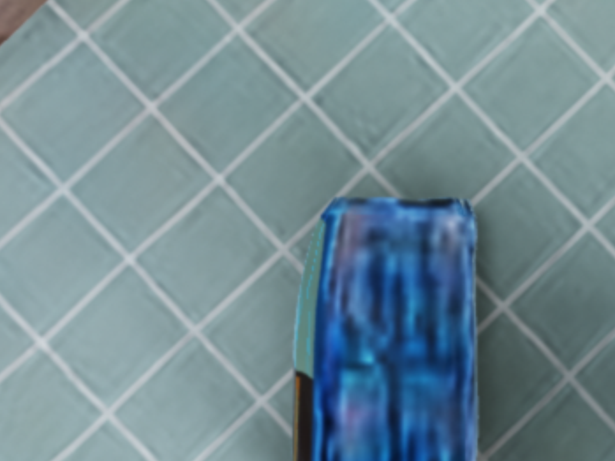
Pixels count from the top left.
> Find the distance between the spot at pixel (393, 229) and the spot at pixel (251, 301). Answer in cm.
7.6cm
> How long would a straight line from the spot at pixel (517, 264) to the spot at pixel (201, 122) be, in cm?
13.8cm
> What distance is there between the spot at pixel (69, 173) and the spot at pixel (450, 64), in cm?
15.8cm
> Is the spot at pixel (201, 122) out past 30cm from the camera? Reply YES or NO.
NO
> So how far away from us is the spot at pixel (436, 301) in this picture, in cm?
11.5cm
> quick check: the spot at pixel (517, 264) or the spot at pixel (393, 229) closer to cam?
the spot at pixel (393, 229)
> What's the distance from my viewpoint to the spot at pixel (450, 64), in cm?
15.6cm
